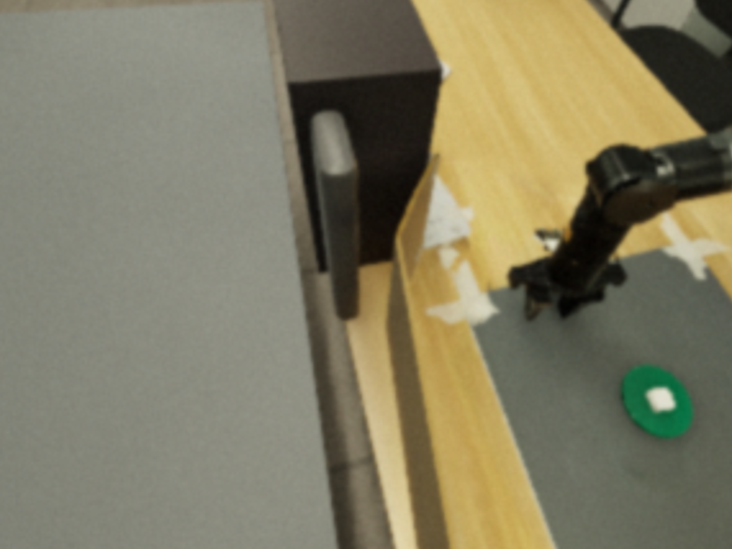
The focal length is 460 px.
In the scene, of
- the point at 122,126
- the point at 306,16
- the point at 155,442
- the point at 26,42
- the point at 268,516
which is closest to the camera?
the point at 306,16

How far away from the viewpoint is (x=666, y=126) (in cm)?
80.7

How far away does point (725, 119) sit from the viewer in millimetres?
1198

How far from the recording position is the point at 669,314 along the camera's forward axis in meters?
0.624

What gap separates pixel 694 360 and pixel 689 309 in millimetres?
79

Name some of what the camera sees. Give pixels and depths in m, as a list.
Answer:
- green lid (640, 406): 0.561 m

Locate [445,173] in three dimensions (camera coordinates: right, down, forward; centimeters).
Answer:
(14.0, -17.6, 75.1)

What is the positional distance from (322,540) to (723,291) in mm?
640

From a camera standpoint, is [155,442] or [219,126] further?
[219,126]

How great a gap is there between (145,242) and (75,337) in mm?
145

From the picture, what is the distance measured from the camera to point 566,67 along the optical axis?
88.9 cm

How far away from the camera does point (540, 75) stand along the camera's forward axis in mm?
876

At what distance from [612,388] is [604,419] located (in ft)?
0.139

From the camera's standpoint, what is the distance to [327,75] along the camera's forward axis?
37.6 centimetres

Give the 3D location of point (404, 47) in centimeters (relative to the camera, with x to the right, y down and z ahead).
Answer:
(3.8, -20.9, 39.6)

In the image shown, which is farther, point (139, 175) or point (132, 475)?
point (139, 175)

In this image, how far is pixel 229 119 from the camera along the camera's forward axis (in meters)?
0.809

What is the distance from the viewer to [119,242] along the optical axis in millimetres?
691
